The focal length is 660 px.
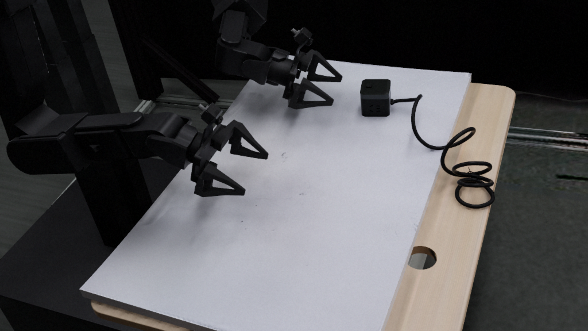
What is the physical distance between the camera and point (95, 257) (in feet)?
5.798

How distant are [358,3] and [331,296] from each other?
5.357 feet

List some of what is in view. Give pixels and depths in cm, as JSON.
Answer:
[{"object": "black cube power socket", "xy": [380, 97], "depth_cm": 135.6}]

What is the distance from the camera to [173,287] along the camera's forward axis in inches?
42.56

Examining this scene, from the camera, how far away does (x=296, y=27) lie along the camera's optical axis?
2.565 m

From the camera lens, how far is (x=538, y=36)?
2.321 meters

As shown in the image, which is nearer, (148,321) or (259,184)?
(148,321)

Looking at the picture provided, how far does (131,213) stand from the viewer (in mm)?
1822

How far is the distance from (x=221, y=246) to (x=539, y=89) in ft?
5.683

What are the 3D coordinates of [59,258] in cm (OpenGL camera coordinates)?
(-63.3, -25.2, -178.0)

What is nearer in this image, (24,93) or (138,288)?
(138,288)

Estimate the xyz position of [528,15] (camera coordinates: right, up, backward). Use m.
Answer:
(0.807, 0.517, -2.268)

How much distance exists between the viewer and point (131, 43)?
256.9 cm

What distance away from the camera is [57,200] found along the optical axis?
1.973 metres

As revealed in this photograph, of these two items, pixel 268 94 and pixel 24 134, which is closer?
pixel 24 134

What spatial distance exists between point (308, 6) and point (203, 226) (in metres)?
1.488

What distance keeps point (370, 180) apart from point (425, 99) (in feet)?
0.937

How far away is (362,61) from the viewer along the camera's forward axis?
2.605 meters
